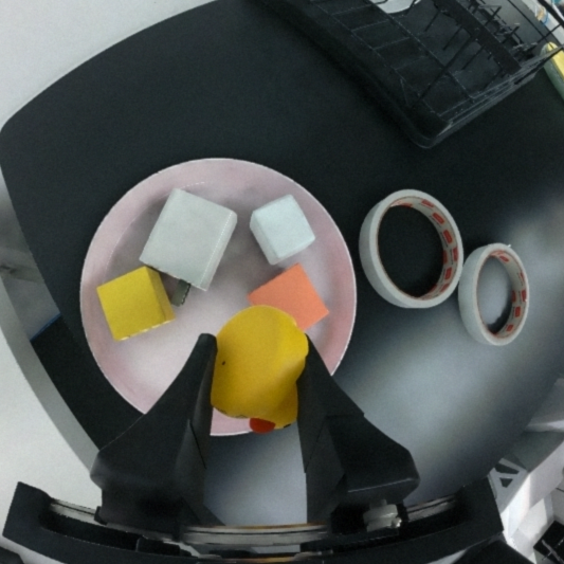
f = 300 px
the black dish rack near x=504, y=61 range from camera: 0.125 m
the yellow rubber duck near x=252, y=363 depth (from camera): 0.104 m
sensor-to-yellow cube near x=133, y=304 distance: 0.159 m
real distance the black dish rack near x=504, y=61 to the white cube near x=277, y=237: 0.200 m
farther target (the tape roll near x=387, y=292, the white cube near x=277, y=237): the tape roll
